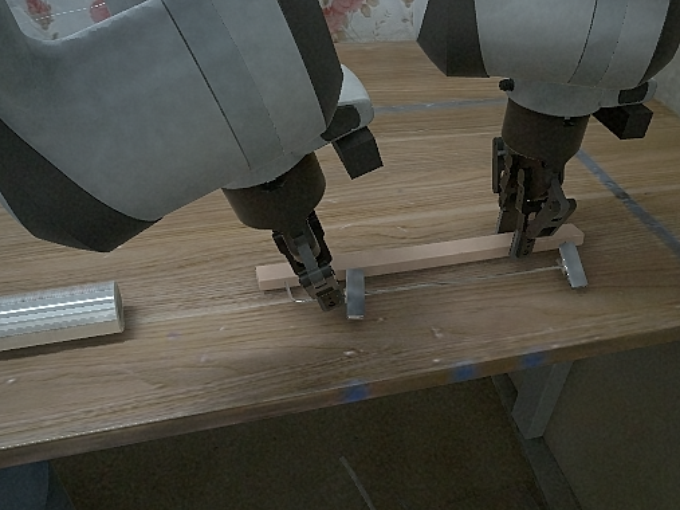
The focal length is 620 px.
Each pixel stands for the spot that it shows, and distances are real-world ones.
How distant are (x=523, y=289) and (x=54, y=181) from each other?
1.530ft

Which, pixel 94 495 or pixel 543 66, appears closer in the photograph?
pixel 543 66

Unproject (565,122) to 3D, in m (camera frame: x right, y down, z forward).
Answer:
(0.199, -0.116, 0.542)

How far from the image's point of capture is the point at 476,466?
1441 millimetres

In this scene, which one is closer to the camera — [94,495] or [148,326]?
[148,326]

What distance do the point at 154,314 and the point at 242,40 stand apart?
35.2cm

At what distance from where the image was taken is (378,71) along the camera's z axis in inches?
40.16

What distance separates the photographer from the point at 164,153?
0.292m

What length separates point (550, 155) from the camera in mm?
553

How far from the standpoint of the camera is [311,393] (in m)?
0.518

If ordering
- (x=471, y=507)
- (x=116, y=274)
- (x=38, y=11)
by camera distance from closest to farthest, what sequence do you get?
(x=116, y=274), (x=38, y=11), (x=471, y=507)

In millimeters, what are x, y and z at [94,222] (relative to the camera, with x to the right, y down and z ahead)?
(-113, -15, 298)

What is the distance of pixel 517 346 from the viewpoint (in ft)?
1.841

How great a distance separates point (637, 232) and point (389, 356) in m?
0.358

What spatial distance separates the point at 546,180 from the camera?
0.566 metres

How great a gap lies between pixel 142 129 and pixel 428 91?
74.8 centimetres

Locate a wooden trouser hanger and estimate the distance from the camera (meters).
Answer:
[388, 259], 0.625 meters

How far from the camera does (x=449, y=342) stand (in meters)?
0.563
